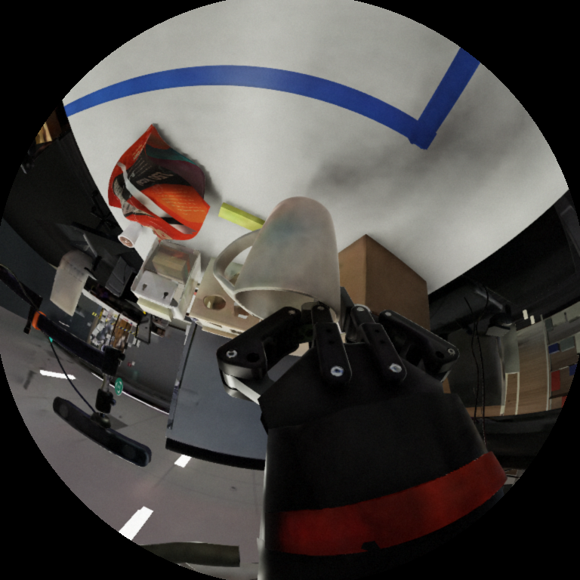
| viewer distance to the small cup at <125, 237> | 32.4 cm |
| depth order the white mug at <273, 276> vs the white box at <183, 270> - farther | The white box |
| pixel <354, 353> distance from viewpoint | 9.2 cm |
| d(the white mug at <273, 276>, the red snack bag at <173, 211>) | 21.1 cm |
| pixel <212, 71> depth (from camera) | 10.6 cm |
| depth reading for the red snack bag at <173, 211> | 23.2 cm |
